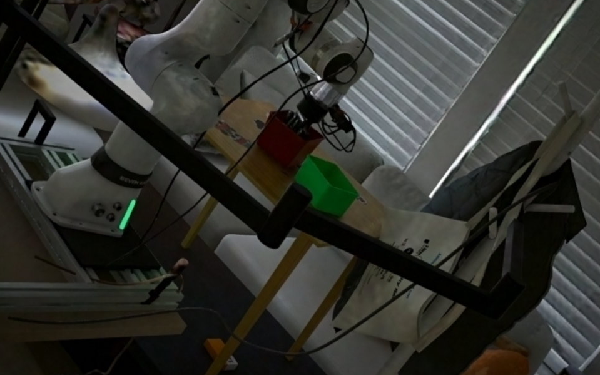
| the green container seen at (326, 193) distance from lens | 7.0ft |
| pixel (242, 28) distance from lens | 5.7ft |
| the cream bag seen at (412, 228) distance from lens | 7.0ft |
| pixel (411, 232) distance from lens | 6.9ft |
| pixel (45, 195) distance from lens | 5.9ft |
